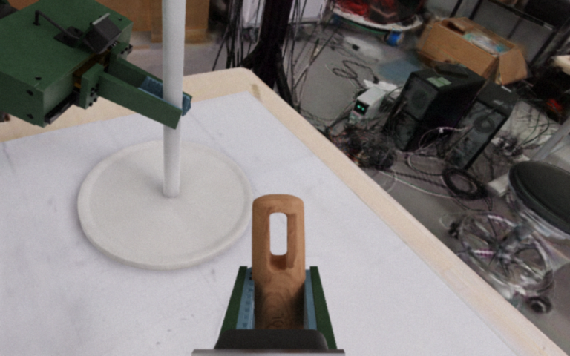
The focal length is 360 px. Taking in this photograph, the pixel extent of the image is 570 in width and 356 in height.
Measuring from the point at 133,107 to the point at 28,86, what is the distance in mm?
89

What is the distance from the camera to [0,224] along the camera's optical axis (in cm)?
38.9

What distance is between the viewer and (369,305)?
41.2cm

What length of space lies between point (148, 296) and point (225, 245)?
0.095 meters

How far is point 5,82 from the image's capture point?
0.278 metres

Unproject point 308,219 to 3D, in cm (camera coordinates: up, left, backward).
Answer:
(-5.7, -3.2, -48.5)

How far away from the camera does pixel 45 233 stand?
39.3cm

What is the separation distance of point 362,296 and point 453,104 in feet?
5.066

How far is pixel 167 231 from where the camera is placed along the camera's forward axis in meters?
0.414

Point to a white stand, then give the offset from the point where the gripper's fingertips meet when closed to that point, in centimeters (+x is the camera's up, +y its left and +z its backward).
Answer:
(152,216), offset (0.7, 15.3, -25.6)

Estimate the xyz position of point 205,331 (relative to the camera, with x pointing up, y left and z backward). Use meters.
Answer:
(-0.151, 0.078, -0.354)

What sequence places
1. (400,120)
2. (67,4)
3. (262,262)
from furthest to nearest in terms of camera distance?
(400,120) > (67,4) > (262,262)

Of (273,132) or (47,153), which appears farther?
(273,132)

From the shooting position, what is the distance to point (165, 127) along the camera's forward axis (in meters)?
0.374

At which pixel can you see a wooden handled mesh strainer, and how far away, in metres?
(272, 273), 0.149 metres

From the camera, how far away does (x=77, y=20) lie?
1.143ft

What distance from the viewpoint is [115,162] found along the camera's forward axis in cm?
47.2

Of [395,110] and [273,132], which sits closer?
[273,132]

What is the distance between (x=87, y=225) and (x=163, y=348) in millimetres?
161
